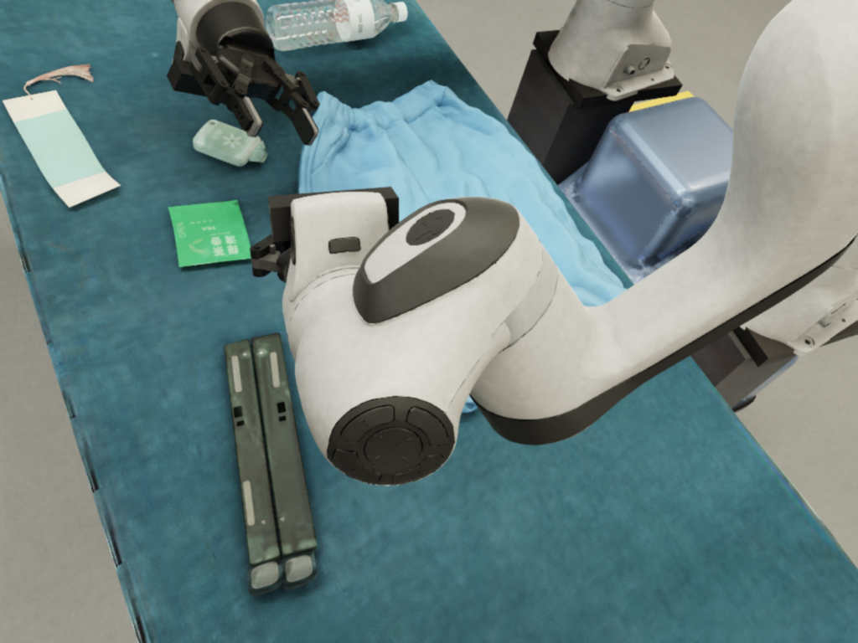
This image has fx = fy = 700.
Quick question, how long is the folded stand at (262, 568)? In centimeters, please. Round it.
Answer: 27 cm.
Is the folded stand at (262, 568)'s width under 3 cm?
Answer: No.
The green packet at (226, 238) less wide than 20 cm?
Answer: Yes.
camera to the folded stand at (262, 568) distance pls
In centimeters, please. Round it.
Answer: 65 cm.
